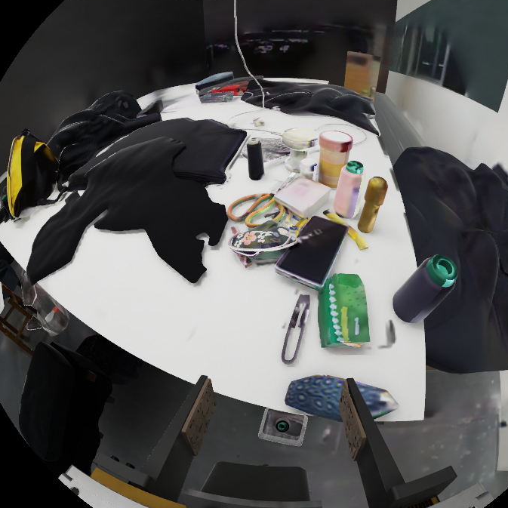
Prompt: Is the separation between the green packet at pixel x=341, y=314 and the tool tip below 10 centimetres?
Response: No.

Prompt: How far from the tips of my gripper is the dark metallic clipper at pixel x=305, y=311? (in centimetres)
Response: 20.3 centimetres.

Prompt: Please tell me how far I should go up or down in the gripper's own frame to center on the point at x=220, y=207. (in centimetres)
Response: Up: 12.9 centimetres.

Prompt: How far must you still advance to be level with the point at x=318, y=377? (in centimetres)
Response: 11.1 centimetres.

Prompt: Does the point at x=156, y=243 lie left or right of the jaws?
Response: Left.

